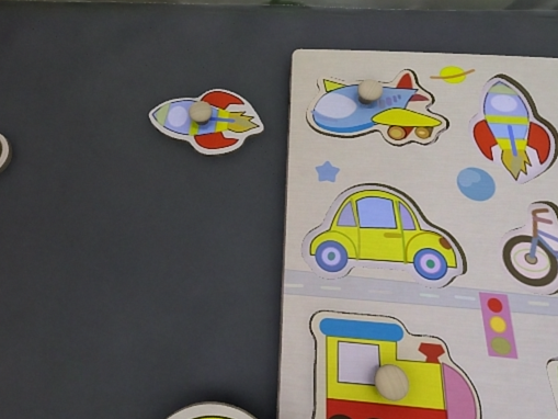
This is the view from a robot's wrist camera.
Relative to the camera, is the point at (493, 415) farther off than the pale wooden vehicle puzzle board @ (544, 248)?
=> no
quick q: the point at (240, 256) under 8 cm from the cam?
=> no
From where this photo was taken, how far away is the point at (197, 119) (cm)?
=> 17.0 cm
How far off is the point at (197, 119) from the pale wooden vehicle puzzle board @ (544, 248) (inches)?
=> 7.4 in
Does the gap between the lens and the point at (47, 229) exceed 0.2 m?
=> no
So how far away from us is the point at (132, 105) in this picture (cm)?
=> 18.2 cm
